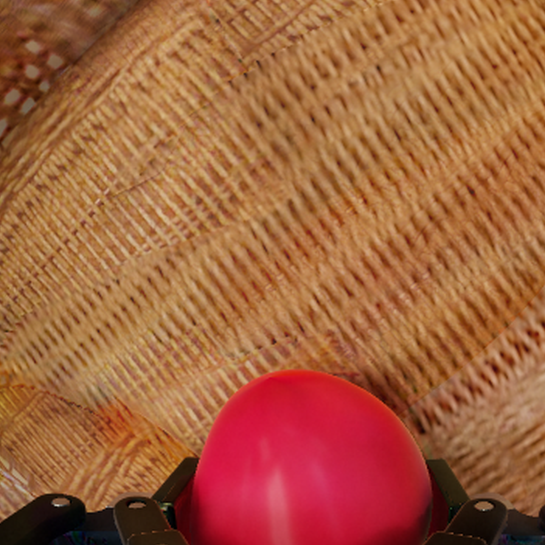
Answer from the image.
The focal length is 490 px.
the surface at (249, 376) camera distance - 0.171 metres
more remote of the surface at (162, 455) and the surface at (492, 309) - the surface at (162, 455)
depth of the surface at (89, 232) - 0.172 metres
camera-to-surface at (528, 482) distance - 0.144 metres
